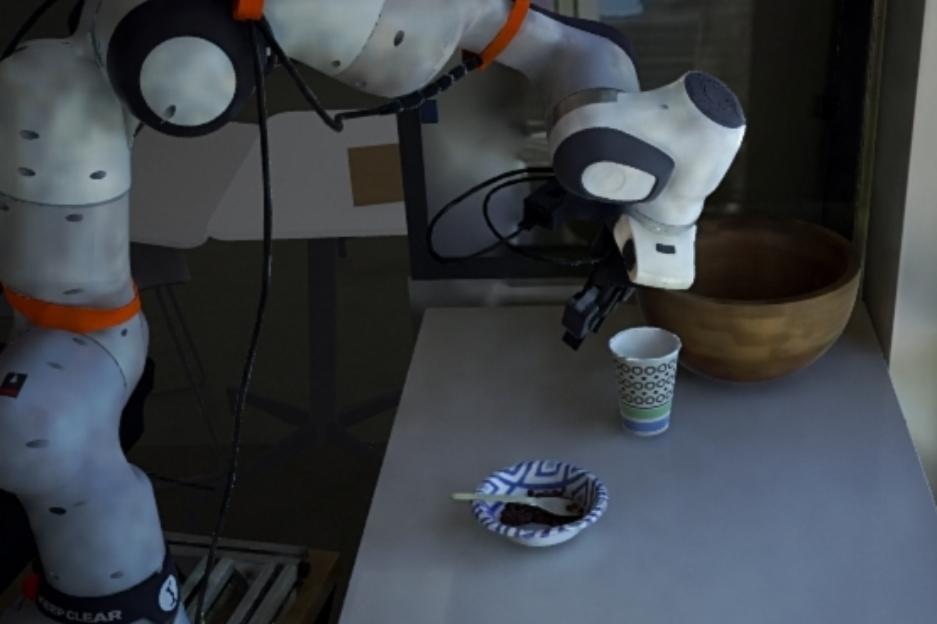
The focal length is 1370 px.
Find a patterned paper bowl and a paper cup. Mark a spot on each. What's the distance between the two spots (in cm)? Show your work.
Patterned paper bowl: pixel (591, 501), depth ≈ 154.4 cm
Paper cup: pixel (636, 376), depth ≈ 165.4 cm
Gap across the image ≈ 15.6 cm
Depth gap = 165.4 - 154.4 = 11.0 cm
Straight-line distance = √(gap across the image² + depth gap²) = √(15.6² + 11.0²) = 19.1 cm
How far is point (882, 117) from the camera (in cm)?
190.1
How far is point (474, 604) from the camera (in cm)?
142.1
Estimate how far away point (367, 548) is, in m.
1.509
